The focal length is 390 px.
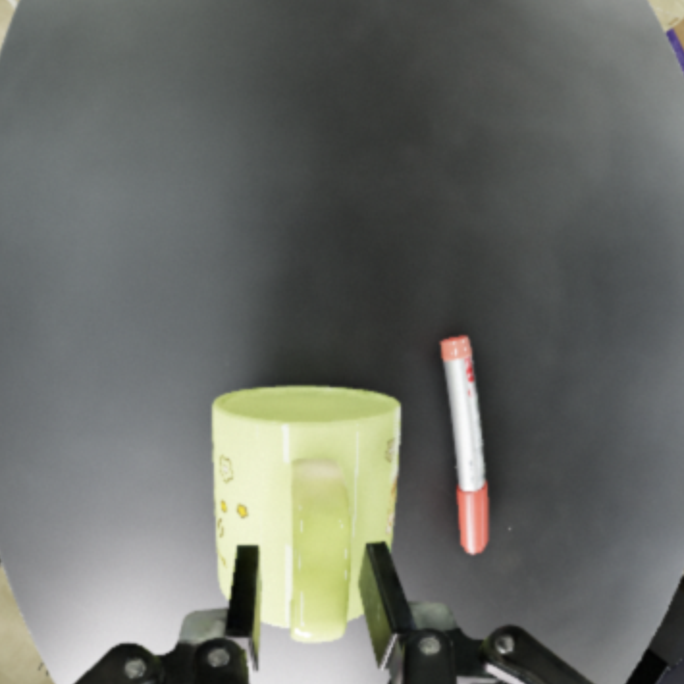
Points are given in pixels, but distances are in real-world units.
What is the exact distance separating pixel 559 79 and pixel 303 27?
0.656 feet

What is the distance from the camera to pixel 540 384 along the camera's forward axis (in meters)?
0.235

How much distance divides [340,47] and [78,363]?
0.263 m

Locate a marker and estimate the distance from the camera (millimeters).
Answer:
[457, 365], 209 millimeters

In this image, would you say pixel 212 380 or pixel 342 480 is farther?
pixel 212 380

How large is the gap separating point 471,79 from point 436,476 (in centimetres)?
26.1

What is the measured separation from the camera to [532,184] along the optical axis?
8.90 inches

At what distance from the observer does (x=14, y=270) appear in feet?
0.613

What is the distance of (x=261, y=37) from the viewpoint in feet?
0.648

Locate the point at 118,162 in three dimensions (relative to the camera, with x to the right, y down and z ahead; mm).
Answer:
(-134, -110, 192)

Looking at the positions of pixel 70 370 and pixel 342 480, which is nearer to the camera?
pixel 342 480

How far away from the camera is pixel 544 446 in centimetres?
23.8

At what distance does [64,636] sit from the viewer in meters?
0.205

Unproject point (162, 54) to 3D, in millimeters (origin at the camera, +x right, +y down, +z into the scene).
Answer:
(-113, -192, 190)

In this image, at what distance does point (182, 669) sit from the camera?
6.3 cm

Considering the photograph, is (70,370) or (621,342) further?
(621,342)

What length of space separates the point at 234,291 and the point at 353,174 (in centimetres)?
9.6

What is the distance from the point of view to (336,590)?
0.100 m
